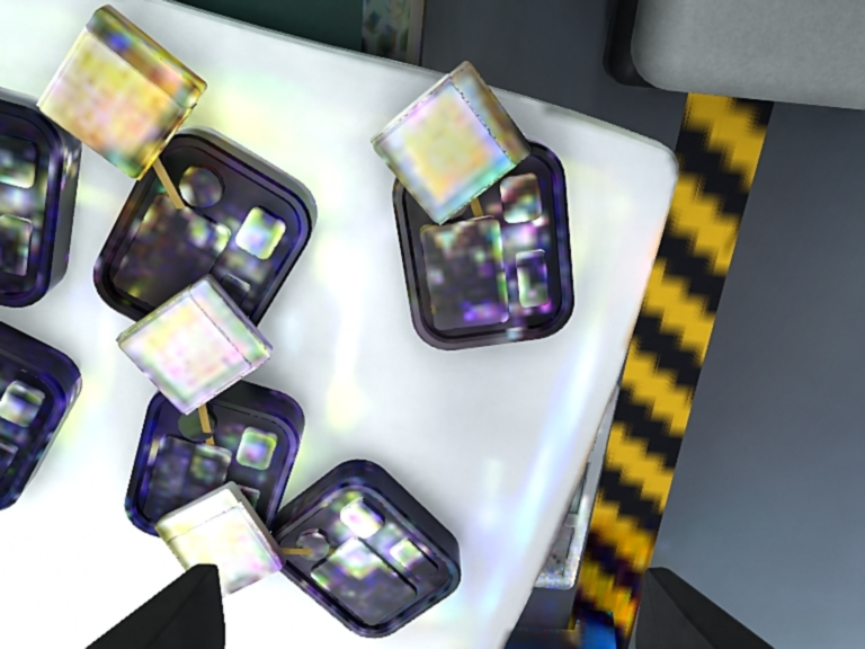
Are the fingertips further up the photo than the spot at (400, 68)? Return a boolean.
false
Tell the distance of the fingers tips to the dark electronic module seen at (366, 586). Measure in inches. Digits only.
4.9
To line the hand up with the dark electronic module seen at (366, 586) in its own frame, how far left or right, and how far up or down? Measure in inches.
0.7 left and 3.2 down
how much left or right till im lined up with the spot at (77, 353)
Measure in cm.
9.3 left
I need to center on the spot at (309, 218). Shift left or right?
left
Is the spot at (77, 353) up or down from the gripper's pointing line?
down
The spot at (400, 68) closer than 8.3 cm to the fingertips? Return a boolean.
false
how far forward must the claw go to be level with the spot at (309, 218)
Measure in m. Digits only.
0.092
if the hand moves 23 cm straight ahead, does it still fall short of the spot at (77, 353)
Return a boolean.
false
